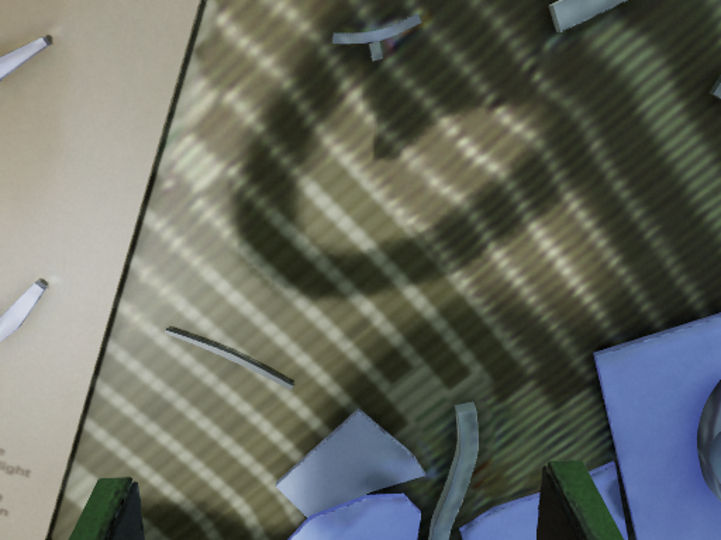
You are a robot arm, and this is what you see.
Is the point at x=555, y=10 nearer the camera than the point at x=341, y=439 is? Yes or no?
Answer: yes
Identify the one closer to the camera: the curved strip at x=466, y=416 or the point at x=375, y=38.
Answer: the point at x=375, y=38
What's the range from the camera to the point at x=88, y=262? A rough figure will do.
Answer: about 11 inches
